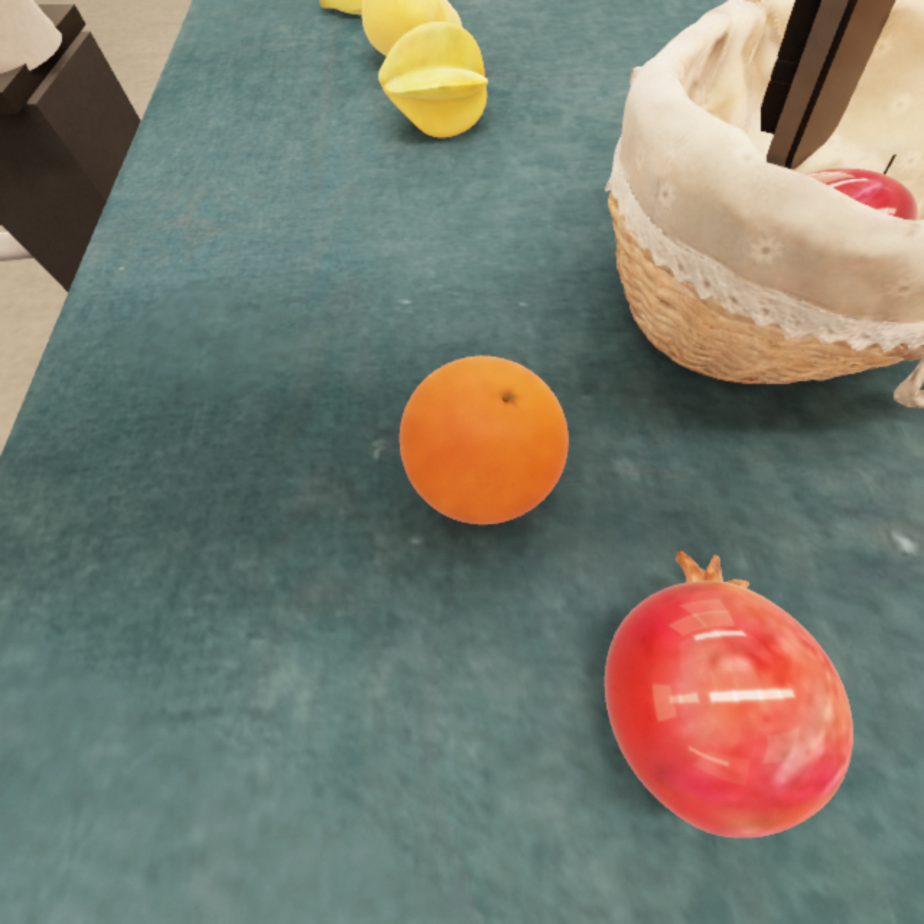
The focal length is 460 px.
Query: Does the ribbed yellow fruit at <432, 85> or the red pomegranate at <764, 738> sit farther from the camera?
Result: The ribbed yellow fruit.
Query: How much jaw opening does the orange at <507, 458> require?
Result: 7.3 centimetres.
